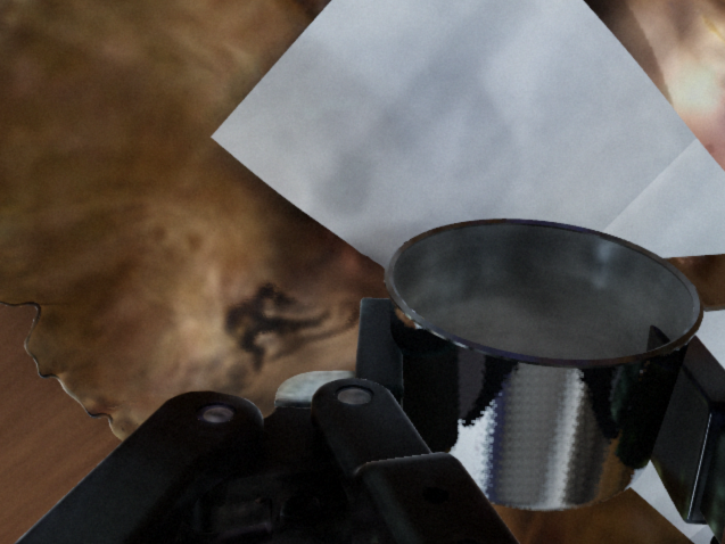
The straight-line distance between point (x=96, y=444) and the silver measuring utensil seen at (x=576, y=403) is 18.4 cm.
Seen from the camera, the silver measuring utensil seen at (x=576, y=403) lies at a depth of 13.0 cm.
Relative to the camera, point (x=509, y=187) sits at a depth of 21.6 cm.
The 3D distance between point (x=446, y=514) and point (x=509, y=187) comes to 13.5 cm.
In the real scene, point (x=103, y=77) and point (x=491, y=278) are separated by 9.5 cm, point to point.
